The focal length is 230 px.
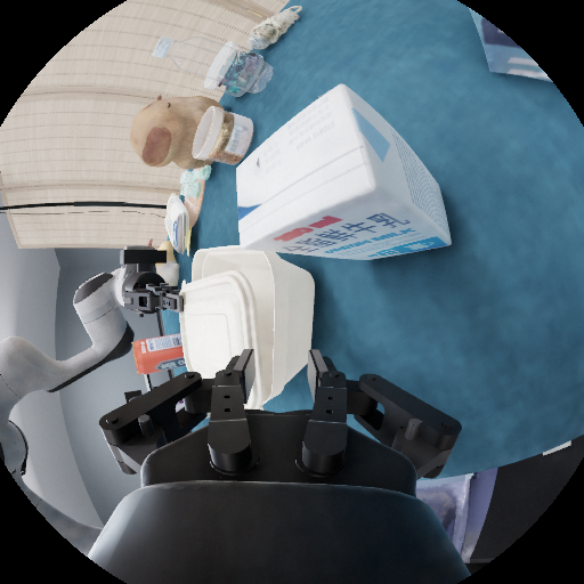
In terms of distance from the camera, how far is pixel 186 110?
10.63 inches

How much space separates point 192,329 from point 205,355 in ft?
0.147

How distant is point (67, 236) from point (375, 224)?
1.606 meters

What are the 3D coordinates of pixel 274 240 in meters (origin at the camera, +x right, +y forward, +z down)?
(-0.007, 0.085, -0.019)

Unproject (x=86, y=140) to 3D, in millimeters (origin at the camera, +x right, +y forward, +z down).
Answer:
(-882, 549, -647)

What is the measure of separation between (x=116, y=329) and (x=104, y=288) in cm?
8.8

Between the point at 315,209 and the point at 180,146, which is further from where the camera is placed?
the point at 180,146

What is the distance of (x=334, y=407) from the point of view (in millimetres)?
74

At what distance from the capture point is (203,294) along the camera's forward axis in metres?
0.243

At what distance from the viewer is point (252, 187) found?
8.3 centimetres

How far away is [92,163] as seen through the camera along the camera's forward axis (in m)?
0.663

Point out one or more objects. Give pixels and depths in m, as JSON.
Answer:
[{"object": "clear plastic bottle", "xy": [220, 67], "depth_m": 0.193}, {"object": "brown jar", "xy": [240, 129], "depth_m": 0.255}, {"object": "green brush", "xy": [204, 172], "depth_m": 0.393}]

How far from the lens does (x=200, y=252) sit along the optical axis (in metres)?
0.269

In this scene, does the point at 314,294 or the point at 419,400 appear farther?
the point at 314,294

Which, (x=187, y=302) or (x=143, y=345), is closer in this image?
(x=187, y=302)

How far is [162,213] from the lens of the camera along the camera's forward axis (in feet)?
3.763

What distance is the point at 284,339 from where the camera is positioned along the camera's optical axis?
0.530 ft

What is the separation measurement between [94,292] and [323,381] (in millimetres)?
459
